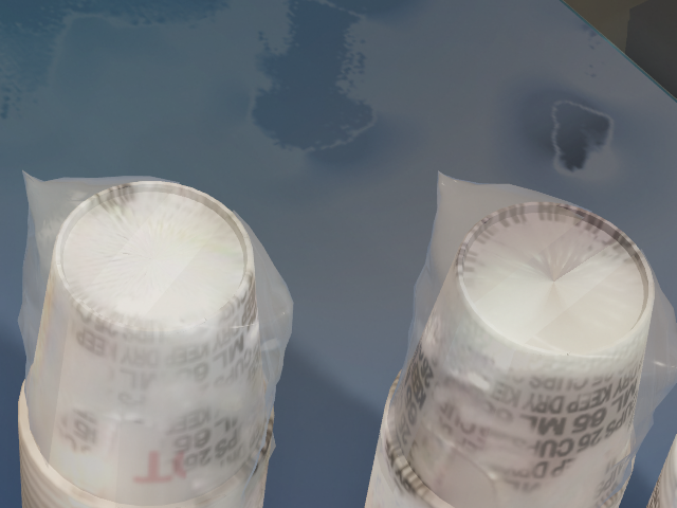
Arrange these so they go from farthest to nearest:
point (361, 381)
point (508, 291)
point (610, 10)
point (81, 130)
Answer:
point (610, 10) → point (81, 130) → point (361, 381) → point (508, 291)

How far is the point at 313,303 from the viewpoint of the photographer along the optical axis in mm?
568

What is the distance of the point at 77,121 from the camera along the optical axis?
60.5cm

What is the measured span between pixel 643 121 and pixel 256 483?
24.9 cm

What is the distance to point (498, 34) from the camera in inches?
25.51

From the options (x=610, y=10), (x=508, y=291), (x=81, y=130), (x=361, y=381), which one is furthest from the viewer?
(x=610, y=10)

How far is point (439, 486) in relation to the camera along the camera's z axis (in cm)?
41.1

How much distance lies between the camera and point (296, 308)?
566 mm

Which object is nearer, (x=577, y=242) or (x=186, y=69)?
(x=577, y=242)

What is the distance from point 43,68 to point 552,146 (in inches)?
6.40

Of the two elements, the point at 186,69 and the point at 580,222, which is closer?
the point at 580,222

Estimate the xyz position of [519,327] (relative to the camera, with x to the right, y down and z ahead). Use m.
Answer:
(0.035, 0.014, 0.380)

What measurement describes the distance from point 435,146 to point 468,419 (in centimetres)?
22.9

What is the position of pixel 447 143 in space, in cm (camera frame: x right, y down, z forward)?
(3.4, -3.5, 61.4)

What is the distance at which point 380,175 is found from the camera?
1.977 ft

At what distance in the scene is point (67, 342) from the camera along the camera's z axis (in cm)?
38.8

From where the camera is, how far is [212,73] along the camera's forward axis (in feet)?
2.045

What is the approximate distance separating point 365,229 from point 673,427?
0.358 feet

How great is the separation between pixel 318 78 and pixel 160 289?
0.251 m

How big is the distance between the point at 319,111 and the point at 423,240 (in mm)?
60

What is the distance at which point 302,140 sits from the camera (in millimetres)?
609

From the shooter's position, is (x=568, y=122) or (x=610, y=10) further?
(x=610, y=10)

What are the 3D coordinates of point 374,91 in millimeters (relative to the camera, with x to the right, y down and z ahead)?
(12, -52, 625)
